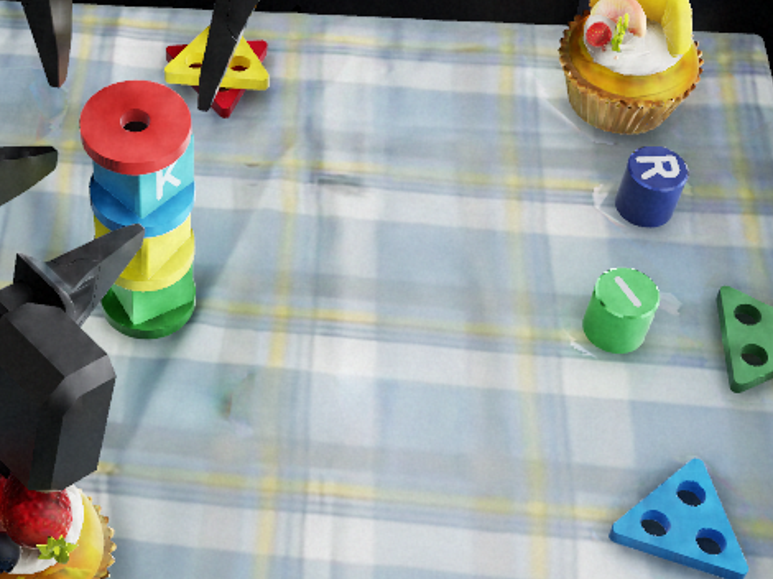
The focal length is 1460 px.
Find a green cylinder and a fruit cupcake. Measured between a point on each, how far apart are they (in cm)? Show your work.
Green cylinder: at (634, 295), depth ≈ 63.9 cm
Fruit cupcake: at (638, 71), depth ≈ 69.4 cm
Offset across the image ≈ 10.6 cm
Depth offset = 69.4 - 63.9 = 5.5 cm
Distance = sqrt(offset across the image^2 + depth offset^2) = sqrt(10.6^2 + 5.5^2) = 11.9 cm
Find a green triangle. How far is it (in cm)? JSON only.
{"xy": [747, 377], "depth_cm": 63.8}
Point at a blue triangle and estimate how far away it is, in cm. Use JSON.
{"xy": [629, 532], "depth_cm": 59.1}
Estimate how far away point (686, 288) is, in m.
0.677
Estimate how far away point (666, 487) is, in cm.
60.3
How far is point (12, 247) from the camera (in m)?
0.693
